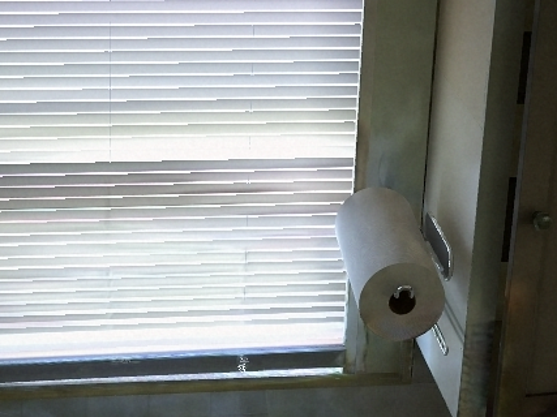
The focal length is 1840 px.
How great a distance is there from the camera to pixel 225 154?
3.037 m

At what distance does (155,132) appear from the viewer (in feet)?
9.854

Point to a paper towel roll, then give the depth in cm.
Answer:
[367, 219], 292.6 cm

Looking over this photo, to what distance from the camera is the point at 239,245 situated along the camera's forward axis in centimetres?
310.6

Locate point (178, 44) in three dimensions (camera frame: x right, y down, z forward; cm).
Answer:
(-16.1, -26.3, 295.1)

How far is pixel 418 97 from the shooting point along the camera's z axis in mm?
3055

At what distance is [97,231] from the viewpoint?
120.32 inches

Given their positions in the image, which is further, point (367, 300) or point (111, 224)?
point (111, 224)

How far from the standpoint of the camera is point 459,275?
2.898m

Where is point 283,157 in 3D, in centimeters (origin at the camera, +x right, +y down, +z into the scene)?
(0.9, -8.6, 305.4)

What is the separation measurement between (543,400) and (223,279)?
0.587 metres

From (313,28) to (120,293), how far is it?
56.0 centimetres

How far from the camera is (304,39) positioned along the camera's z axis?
2981 mm

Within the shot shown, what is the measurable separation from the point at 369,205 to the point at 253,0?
378mm

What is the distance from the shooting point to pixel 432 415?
3.281 metres

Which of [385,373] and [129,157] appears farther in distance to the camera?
[385,373]

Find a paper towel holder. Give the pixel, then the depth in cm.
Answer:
(441,259), 289.5 cm

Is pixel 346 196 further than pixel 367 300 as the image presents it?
Yes

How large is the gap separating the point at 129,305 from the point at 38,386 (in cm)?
21.5
